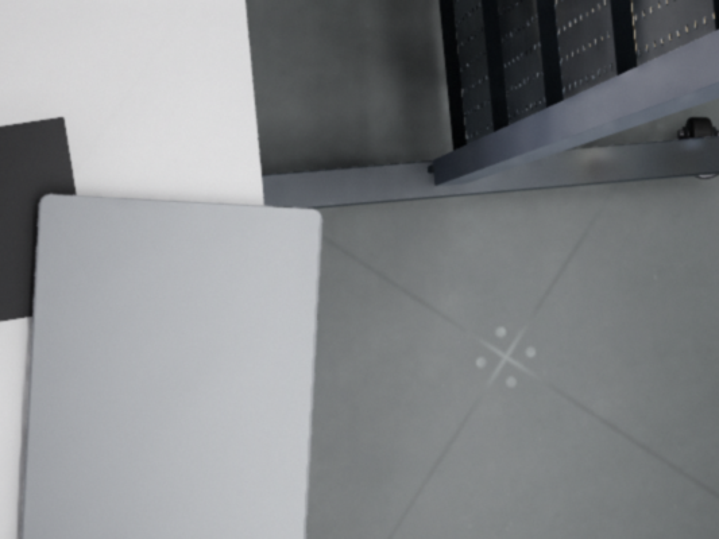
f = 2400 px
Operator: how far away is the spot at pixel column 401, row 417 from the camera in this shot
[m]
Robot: ~2.78 m
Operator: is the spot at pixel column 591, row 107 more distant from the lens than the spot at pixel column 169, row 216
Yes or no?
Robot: No
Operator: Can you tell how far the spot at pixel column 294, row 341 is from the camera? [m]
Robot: ~2.12 m
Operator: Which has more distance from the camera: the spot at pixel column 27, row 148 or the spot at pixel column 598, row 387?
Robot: The spot at pixel column 598, row 387
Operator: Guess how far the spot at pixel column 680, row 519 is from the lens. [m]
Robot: ~2.80 m
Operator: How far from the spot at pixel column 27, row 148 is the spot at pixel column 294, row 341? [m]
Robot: ~0.29 m
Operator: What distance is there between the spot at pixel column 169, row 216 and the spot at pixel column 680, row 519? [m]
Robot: ~0.95 m
